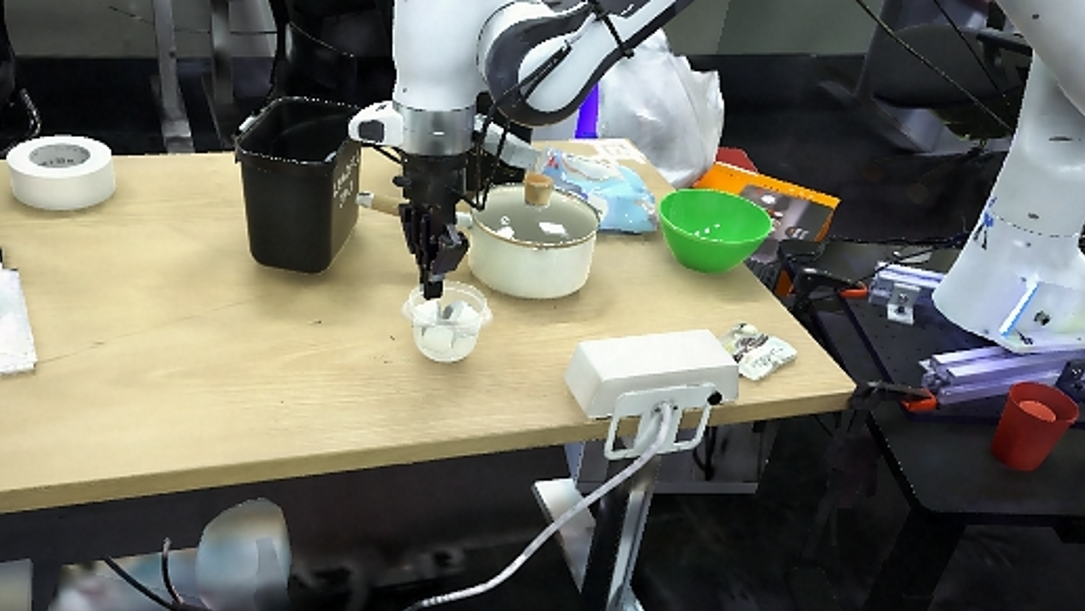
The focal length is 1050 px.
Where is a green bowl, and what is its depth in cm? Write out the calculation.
Position in the image: (708, 219)
Edge pixels: (663, 230), (770, 230)
Size in the image = 770 - 663 = 107 px
Physical size ≈ 15.3 cm
Depth = focal length · physical size / size in the image = 1050 · 15.3 / 107 = 150.1 cm
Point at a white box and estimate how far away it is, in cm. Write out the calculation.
Position in the image: (611, 374)
Edge pixels: (577, 402), (738, 385)
Size in the image = √((738 - 577)² + (402 - 385)²) = 162 px
Physical size ≈ 18.9 cm
Depth = focal length · physical size / size in the image = 1050 · 18.9 / 162 = 122.5 cm
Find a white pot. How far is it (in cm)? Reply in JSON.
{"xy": [492, 269], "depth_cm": 133.7}
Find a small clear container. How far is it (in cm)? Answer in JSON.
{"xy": [454, 336], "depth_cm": 116.3}
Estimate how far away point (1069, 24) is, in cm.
107.4
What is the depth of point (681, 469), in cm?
214.1
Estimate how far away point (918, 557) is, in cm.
149.6
